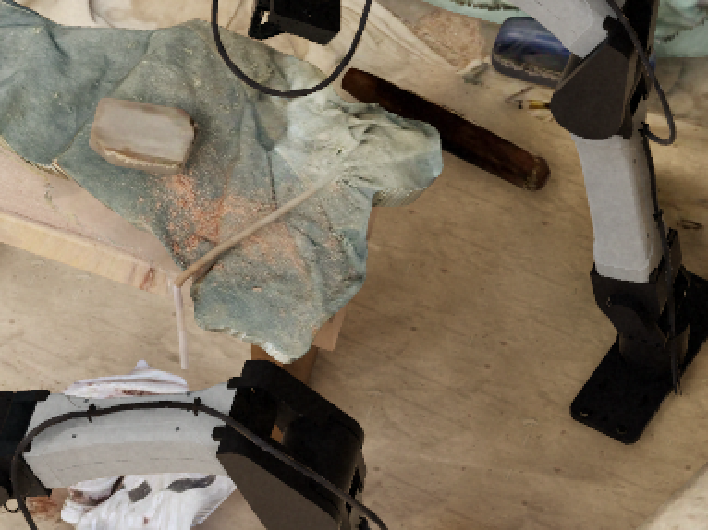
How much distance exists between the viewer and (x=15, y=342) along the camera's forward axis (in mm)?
3281

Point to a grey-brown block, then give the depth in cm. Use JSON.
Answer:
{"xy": [163, 133], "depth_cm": 304.3}

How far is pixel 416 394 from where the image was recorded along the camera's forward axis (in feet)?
10.640

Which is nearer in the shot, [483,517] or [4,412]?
[4,412]

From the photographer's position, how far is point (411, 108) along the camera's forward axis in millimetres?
3411

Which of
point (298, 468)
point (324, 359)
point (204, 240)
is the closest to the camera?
point (298, 468)

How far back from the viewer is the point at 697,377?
3253 millimetres

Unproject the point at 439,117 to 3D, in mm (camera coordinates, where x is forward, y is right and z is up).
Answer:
(3400, 82, 142)

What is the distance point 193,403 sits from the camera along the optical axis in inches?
106.59

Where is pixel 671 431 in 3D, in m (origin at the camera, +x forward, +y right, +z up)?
(3.217, 0.290, -0.152)

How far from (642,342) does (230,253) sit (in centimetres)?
41.5

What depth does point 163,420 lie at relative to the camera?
2717 mm

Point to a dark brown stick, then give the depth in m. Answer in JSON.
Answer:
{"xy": [479, 154], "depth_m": 3.383}

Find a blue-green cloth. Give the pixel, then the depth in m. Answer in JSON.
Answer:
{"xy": [304, 255], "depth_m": 3.009}

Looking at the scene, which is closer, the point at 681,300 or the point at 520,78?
the point at 681,300

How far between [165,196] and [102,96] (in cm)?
14.8

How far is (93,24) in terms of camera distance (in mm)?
3494

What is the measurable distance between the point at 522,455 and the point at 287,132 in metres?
0.379

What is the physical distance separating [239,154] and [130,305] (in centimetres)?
29.5

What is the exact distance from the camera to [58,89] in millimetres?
3128
